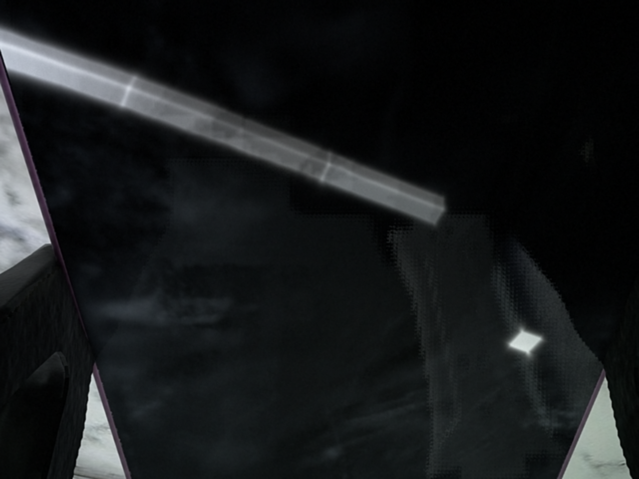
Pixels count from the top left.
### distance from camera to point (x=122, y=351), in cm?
9.0 cm

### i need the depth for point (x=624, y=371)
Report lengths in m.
0.084 m

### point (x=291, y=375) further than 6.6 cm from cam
yep

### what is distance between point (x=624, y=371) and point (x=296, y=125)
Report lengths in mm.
52 mm

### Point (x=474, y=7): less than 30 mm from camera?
nope

